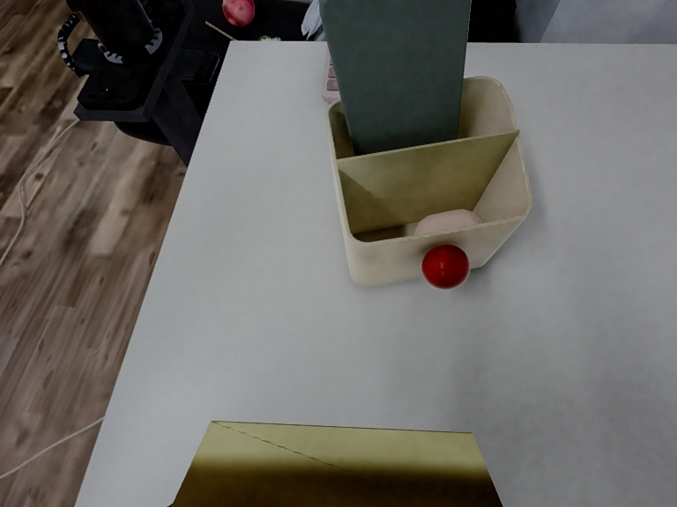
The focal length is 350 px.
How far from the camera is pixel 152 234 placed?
123.6cm

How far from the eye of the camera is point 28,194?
1341mm

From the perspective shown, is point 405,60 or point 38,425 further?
point 38,425

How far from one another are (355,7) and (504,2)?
3.017 feet

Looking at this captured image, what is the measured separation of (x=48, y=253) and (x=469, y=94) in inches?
57.97

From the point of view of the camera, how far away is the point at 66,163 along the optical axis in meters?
1.397

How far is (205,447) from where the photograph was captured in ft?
0.256

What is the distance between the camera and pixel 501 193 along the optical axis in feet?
0.852

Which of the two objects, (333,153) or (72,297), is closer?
(333,153)

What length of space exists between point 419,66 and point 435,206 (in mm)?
112

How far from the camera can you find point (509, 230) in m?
0.235

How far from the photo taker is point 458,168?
25.1cm

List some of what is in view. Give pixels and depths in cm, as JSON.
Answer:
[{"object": "beige pen holder", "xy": [392, 195], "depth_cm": 26.9}]

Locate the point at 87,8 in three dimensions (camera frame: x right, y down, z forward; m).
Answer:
(-0.254, -0.248, 0.358)

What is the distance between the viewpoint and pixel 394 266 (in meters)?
0.261

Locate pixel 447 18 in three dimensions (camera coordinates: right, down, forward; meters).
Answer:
(0.061, -0.131, 0.198)

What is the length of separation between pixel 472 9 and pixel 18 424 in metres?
1.643

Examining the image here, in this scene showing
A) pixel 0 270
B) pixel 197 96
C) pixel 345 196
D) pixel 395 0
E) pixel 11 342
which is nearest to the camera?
pixel 395 0
